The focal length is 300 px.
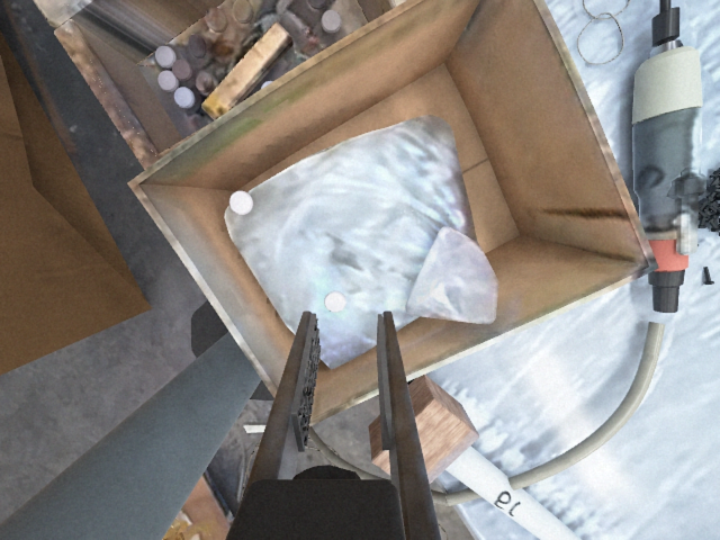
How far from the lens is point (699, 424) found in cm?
33.7

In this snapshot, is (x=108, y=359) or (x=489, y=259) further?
(x=108, y=359)

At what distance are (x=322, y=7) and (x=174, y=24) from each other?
12.0cm

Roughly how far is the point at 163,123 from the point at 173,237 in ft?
0.448

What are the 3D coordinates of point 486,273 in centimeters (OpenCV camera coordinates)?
(7.9, 0.2, 18.5)

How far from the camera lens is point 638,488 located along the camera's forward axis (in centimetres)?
35.1

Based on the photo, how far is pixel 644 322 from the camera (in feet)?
1.042

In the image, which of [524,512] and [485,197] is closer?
[485,197]

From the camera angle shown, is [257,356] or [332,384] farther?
[332,384]

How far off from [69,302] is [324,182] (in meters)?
0.849

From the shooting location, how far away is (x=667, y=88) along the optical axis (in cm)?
24.7

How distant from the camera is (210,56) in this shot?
0.252 metres

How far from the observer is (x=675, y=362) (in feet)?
1.066

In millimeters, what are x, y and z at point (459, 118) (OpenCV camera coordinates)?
(94, -143, 281)

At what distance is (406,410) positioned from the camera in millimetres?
96

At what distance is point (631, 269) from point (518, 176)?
0.114m

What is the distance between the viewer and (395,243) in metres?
0.226
